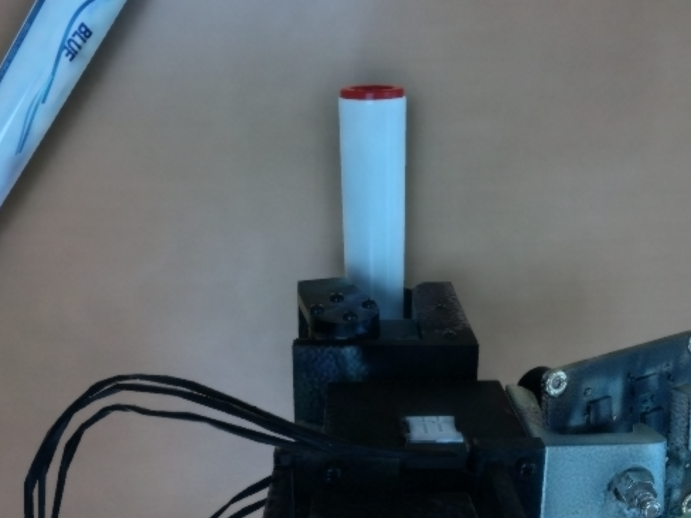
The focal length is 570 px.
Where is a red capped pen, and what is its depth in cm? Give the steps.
Location: (360, 180)
Edge pixels: (342, 201), (404, 201)
Size in pixels = 404 - 342 = 62 px
Actual size ~ 1.7 cm
Depth = focal length * actual size / size in pixels = 570 * 1.7 / 62 = 15.6 cm
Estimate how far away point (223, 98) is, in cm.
17.5
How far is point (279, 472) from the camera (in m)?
0.086
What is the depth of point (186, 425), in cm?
21.6
